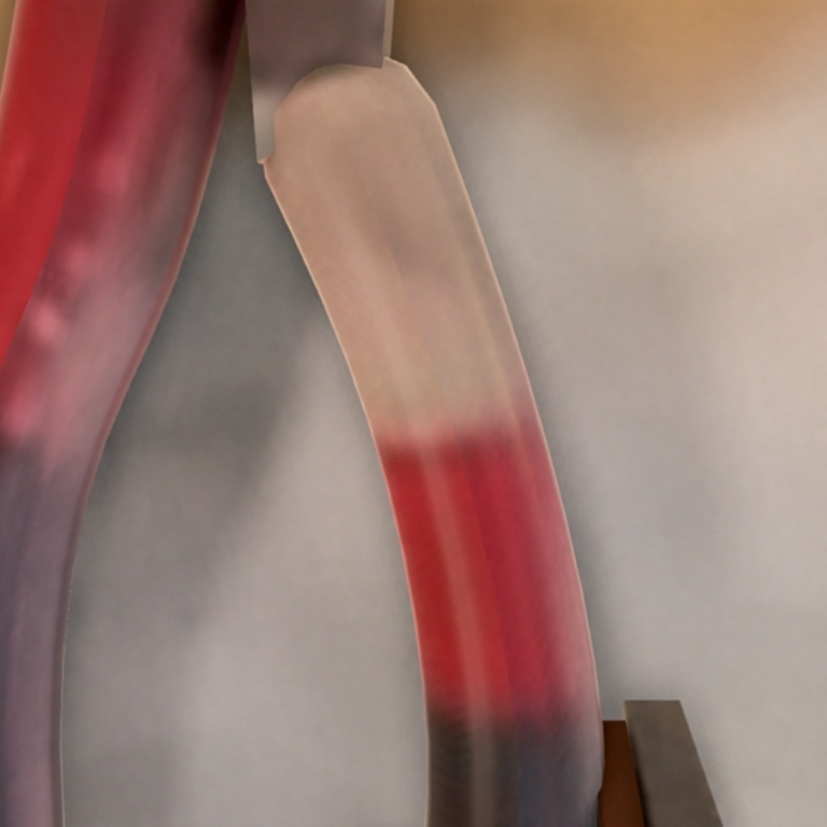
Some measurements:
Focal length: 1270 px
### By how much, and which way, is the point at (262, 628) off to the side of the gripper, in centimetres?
0.1 left

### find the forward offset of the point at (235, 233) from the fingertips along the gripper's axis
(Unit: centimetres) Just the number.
2.5

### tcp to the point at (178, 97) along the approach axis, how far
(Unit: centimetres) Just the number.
0.8

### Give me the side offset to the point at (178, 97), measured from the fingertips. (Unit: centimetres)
0.3 left

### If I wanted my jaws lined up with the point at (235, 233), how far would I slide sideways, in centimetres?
0.3 left

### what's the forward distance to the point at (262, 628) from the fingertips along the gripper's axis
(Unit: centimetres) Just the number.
1.0

